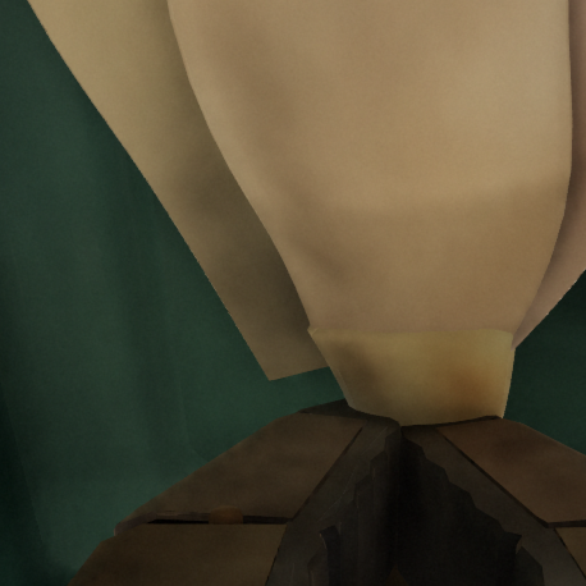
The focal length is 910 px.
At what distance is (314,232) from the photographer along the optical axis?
95 millimetres

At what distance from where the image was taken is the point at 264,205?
95mm

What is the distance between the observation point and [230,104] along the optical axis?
0.088 m

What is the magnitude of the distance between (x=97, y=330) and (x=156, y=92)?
0.056 meters

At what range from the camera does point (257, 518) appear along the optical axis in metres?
0.085

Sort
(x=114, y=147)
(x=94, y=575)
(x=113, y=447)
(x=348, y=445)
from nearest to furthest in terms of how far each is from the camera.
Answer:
(x=94, y=575)
(x=348, y=445)
(x=114, y=147)
(x=113, y=447)

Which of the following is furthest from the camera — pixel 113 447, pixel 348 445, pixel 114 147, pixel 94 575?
pixel 113 447

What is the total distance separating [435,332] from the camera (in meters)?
0.104

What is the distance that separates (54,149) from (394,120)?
6.6 cm

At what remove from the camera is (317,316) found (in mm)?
106

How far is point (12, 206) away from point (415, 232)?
0.071m

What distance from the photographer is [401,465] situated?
109 mm

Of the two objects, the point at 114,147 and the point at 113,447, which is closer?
the point at 114,147

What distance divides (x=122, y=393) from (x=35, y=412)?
1.5cm

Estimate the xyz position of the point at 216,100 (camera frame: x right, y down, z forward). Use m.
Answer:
(-0.007, -0.018, 0.088)

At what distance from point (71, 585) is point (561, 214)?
2.40 inches

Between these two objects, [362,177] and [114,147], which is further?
[114,147]

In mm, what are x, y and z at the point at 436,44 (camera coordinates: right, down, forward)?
(13, -22, 81)

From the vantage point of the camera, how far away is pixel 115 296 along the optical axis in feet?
0.474

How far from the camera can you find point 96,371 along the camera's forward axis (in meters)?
0.151

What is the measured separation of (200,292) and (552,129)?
69mm

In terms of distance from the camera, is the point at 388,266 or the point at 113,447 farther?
the point at 113,447

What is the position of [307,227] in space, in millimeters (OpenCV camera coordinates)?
(2, -7, 95)
